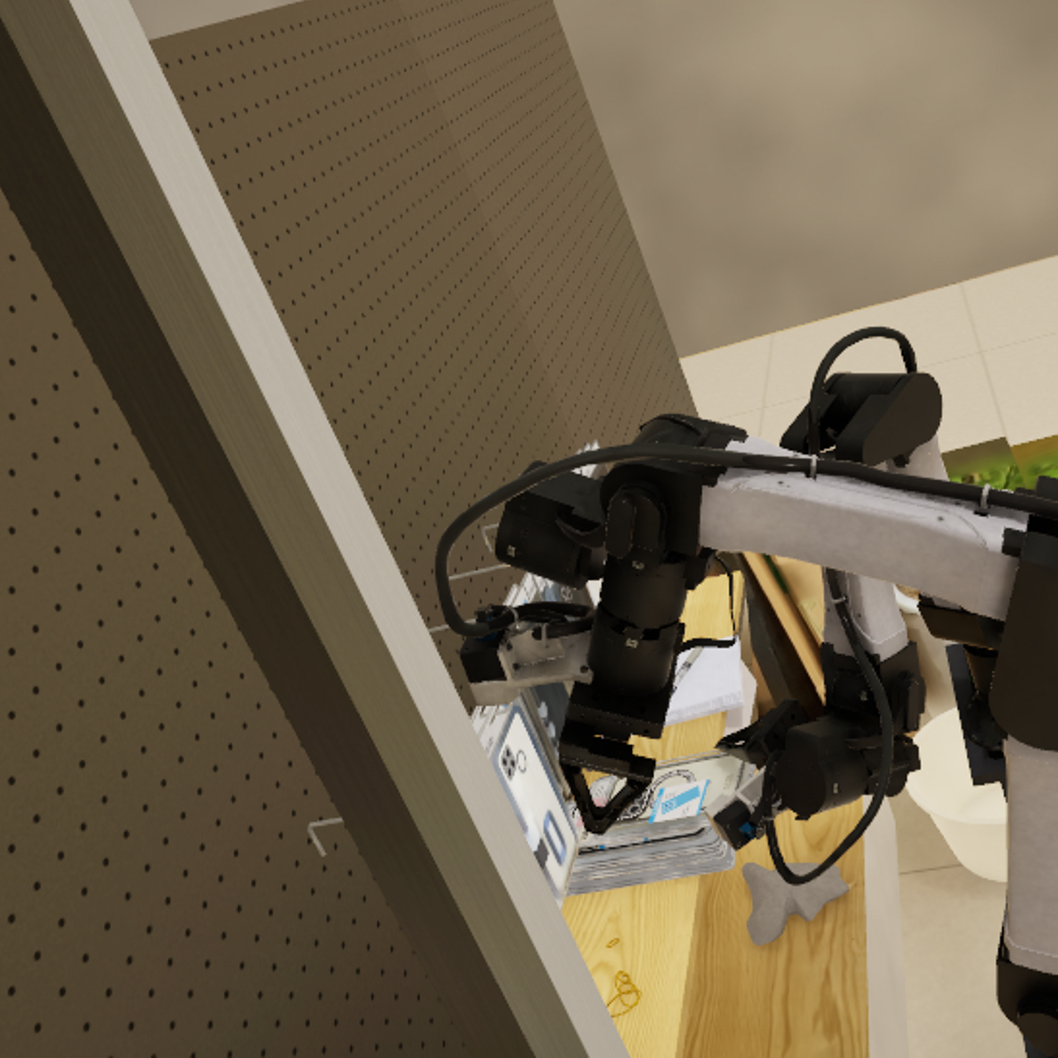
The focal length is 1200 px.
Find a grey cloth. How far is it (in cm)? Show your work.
Location: (766, 904)
Endpoints: (752, 904), (839, 895)
Size in pixels = √((839 - 752)² + (904 - 895)²) = 87 px
Actual size ≈ 10.6 cm
Distance = focal length × actual size / size in pixels = 1200 × 10.6 / 87 = 146.2 cm
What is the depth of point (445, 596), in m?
0.76
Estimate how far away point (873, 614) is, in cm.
105.7
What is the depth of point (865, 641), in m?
1.06
